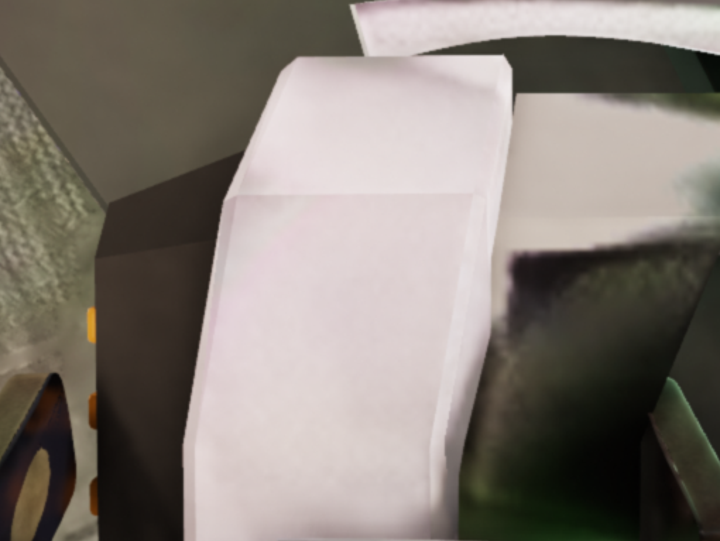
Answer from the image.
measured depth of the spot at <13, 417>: 146 mm
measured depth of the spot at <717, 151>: 155 mm
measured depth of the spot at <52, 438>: 157 mm
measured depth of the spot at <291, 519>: 144 mm
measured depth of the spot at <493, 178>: 149 mm
